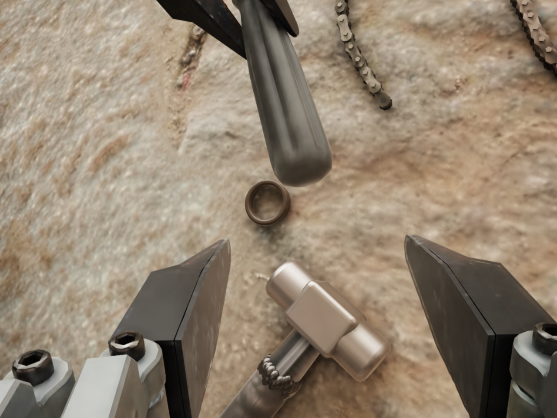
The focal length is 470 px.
Work out how the tool tip must move in its own frame to touch the dark metal bicycle chain seen at (351, 50). I need it in centimeters. Answer in JSON. Use signs: + is left and up and forward. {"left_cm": -3.2, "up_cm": 5.1, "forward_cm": 20.8}
fingertips—the metal ring seen at (256, 190) distance in centimeters? Answer in JSON. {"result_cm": 19.6}
Going 5 centimetres along the direction the fingers point: short of the hammer seen at (308, 314) still? Answer in JSON. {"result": true}
What left-right shift would put the TCP in line with the spot at (270, 134) in centimeters? Answer in JSON. Use signs: + is left. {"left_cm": 1.5}
